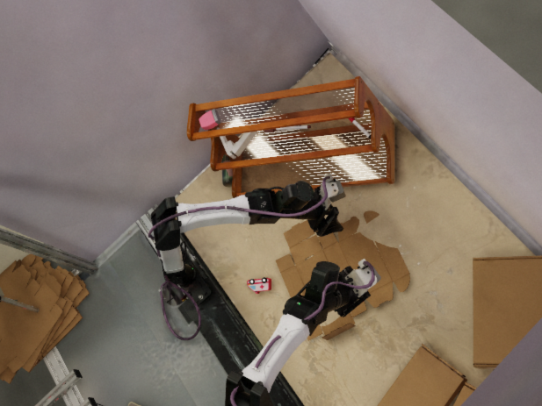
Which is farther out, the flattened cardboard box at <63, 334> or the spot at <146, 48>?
The flattened cardboard box at <63, 334>.
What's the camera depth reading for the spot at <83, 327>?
241 cm.
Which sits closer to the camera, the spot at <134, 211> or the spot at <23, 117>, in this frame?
The spot at <23, 117>.
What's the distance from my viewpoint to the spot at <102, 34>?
188 cm.
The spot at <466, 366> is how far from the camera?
188 cm.
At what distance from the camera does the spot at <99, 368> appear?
233 cm.
